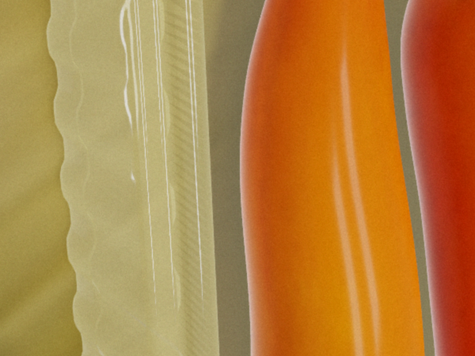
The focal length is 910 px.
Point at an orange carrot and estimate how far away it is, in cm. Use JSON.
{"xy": [302, 286], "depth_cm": 14.2}
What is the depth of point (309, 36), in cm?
13.8
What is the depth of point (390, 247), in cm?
14.1
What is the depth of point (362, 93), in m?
0.138
